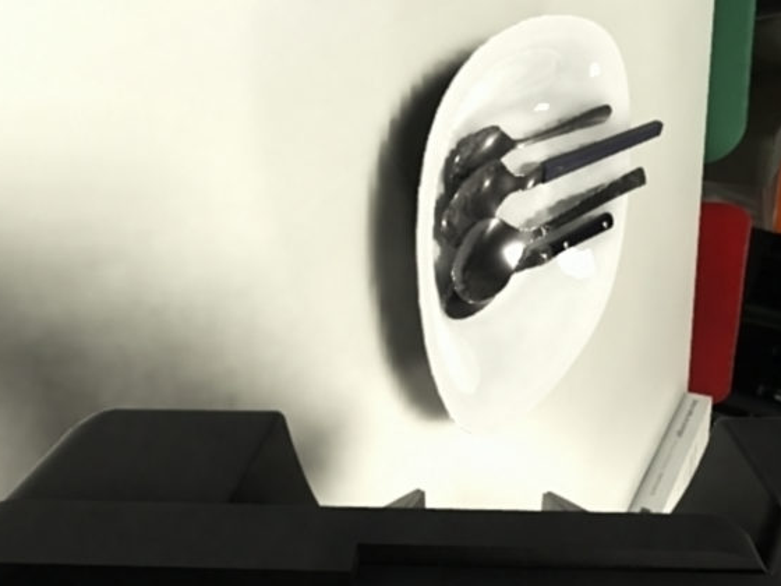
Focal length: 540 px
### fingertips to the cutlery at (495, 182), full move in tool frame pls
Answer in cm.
0.7 cm to the right; 4.0 cm up; 17.0 cm forward

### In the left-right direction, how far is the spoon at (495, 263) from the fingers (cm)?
0.8 cm to the right

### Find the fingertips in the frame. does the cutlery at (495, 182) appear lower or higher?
higher

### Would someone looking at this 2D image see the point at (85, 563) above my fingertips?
nope

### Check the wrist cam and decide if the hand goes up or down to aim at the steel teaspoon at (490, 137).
up

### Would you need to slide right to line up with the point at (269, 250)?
nope

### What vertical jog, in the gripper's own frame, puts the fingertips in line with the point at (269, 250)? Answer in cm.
4.5 cm up

